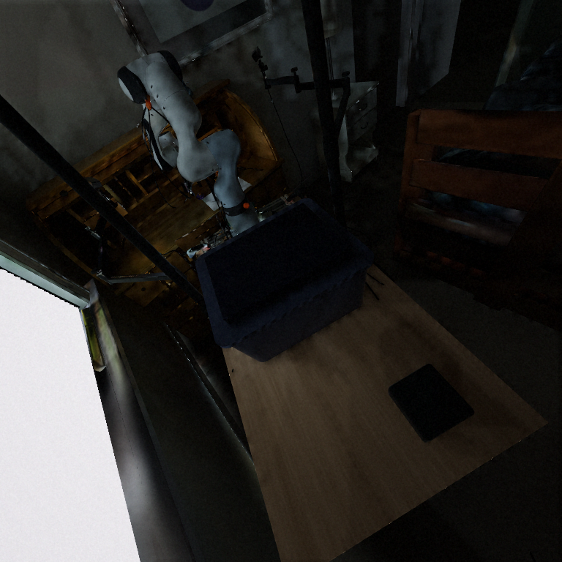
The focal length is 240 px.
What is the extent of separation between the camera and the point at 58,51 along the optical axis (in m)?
1.126

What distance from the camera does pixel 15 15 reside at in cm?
101.1

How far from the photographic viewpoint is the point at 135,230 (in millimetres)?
646

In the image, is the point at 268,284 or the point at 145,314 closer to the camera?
the point at 268,284

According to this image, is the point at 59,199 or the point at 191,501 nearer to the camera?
the point at 191,501

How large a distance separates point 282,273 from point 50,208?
4.255ft

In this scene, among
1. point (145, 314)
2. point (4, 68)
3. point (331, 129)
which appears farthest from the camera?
point (145, 314)

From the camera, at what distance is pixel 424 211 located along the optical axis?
122.7cm

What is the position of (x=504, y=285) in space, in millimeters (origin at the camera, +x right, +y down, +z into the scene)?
(1127, 24, 1191)

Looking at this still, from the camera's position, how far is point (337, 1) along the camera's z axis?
157.6cm

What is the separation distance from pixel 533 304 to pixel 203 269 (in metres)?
1.536

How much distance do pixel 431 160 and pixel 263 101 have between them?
1.446m

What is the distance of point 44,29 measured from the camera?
1073mm

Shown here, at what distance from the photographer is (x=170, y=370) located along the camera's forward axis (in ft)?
4.111

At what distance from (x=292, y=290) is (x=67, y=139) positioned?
61.98 inches

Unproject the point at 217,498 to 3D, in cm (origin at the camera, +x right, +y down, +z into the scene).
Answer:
(-20.2, 69.5, 75.4)

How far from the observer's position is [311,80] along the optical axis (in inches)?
80.91
